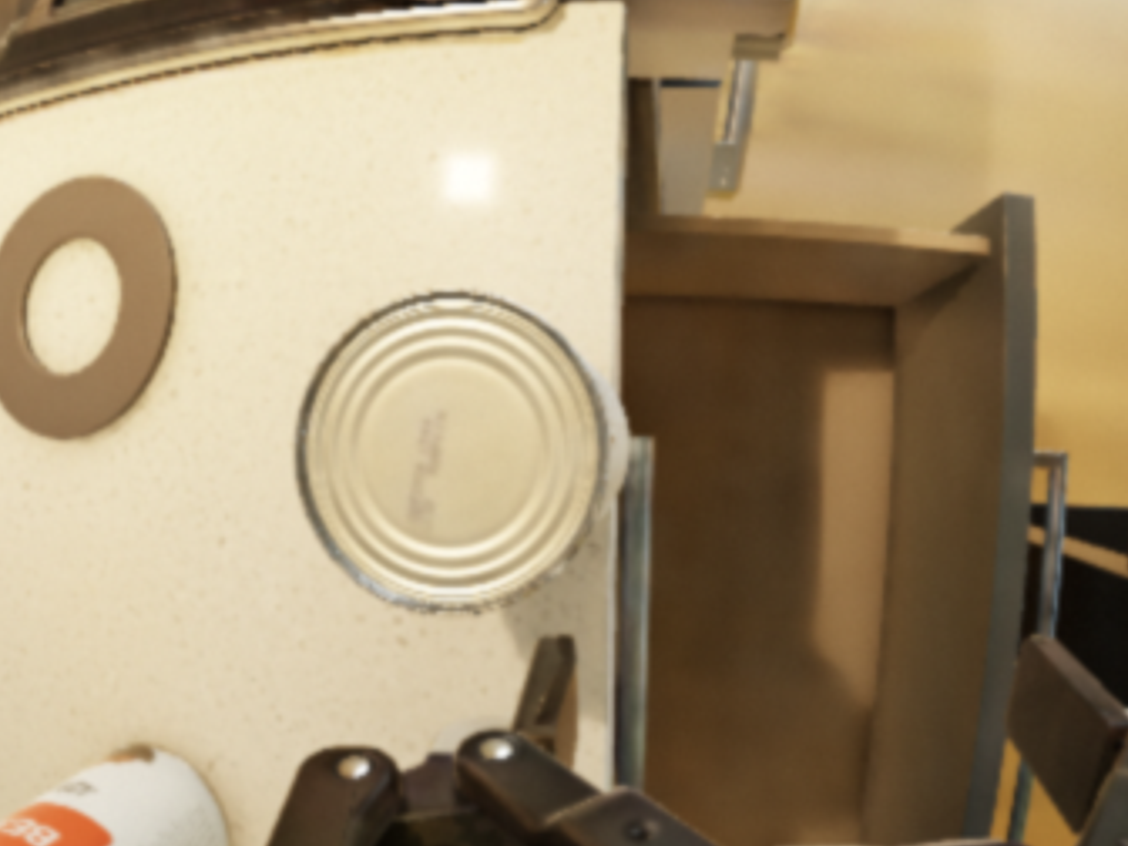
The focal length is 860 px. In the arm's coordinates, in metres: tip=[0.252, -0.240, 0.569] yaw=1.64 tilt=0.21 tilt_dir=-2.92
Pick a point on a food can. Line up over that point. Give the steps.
Food can: pixel (438, 508)
Where the gripper would land: (699, 481)
Offset right in the image ≈ -0.079 m
Offset up in the image ≈ 0.026 m, ignoring height (the point only appears below the landing spot because of the viewpoint)
Image right, in the arm's axes = (cos(yaw), sin(yaw)) = (cos(1.64), sin(1.64)) = (-0.069, 0.998)
Image up, in the arm's axes = (-sin(yaw), cos(yaw)) = (-0.998, -0.069)
Move = offset right × image right + offset up × image up = -0.079 × (-0.069, 0.998) + 0.026 × (-0.998, -0.069) = (-0.020, -0.081) m
Goal = tip + move = (0.252, -0.240) + (-0.020, -0.081) = (0.232, -0.321) m
Distance to move = √((-0.020)² + (-0.081)²) = 0.083 m
Lined up to begin with (within 0.02 m)? 0.083 ≥ 0.02, so no
